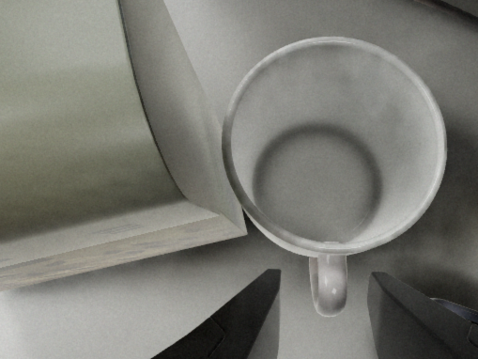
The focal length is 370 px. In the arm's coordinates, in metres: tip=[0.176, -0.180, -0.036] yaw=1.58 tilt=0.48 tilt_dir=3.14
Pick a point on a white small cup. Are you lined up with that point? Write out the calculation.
White small cup: at (299, 136)
Going straight down, the gripper lands at: (320, 285)
Offset right in the image ~ -0.007 m
Offset up in the image ~ 0.059 m
Image right, in the arm's axes = (cos(yaw), sin(yaw)) = (cos(1.58), sin(1.58)) = (-0.009, 1.000)
Image up, in the arm's axes = (-sin(yaw), cos(yaw)) = (-1.000, -0.009)
Move = offset right * image right + offset up * image up = -0.007 * (-0.009, 1.000) + 0.059 * (-1.000, -0.009) = (-0.059, -0.008) m
New position = tip + move = (0.176, -0.180) + (-0.059, -0.008) = (0.117, -0.188) m
Distance to move = sqrt((-0.059)**2 + (-0.008)**2) = 0.060 m
Lined up (within 0.02 m)? 0.060 >= 0.02, so no
